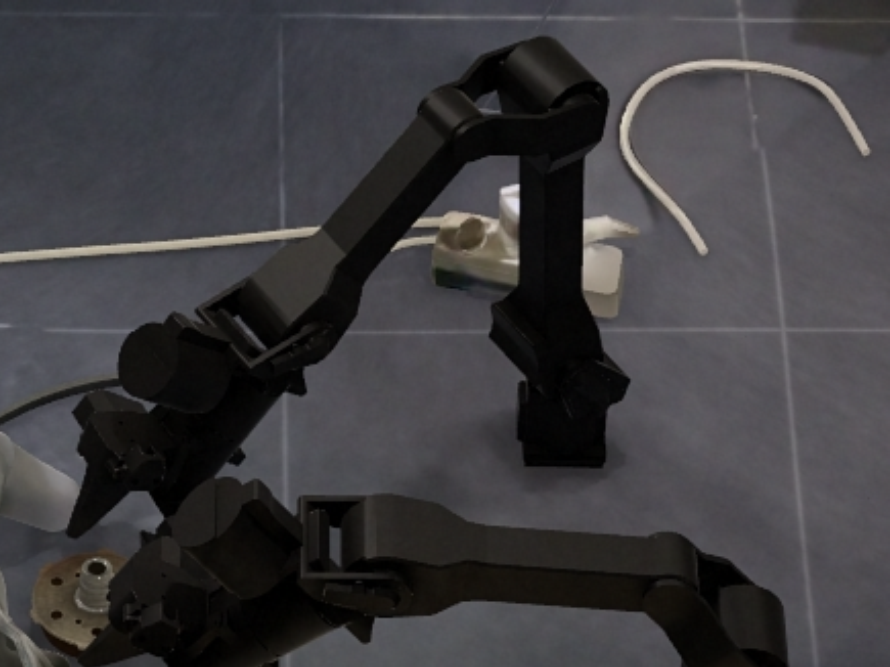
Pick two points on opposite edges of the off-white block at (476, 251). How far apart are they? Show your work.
Actual size ≈ 5.9 cm
Edge pixels: (471, 290), (481, 217)
Size in the image = √((481 - 471)² + (290 - 217)²) = 74 px
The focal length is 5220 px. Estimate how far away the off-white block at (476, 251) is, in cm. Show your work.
Distance = focal length × actual size / size in the image = 5220 × 5.9 / 74 = 416.2 cm
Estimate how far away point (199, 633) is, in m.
3.419
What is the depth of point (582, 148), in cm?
381.8
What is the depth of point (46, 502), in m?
3.973
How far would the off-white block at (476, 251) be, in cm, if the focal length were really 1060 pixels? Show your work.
Distance = focal length × actual size / size in the image = 1060 × 5.9 / 74 = 84.5 cm
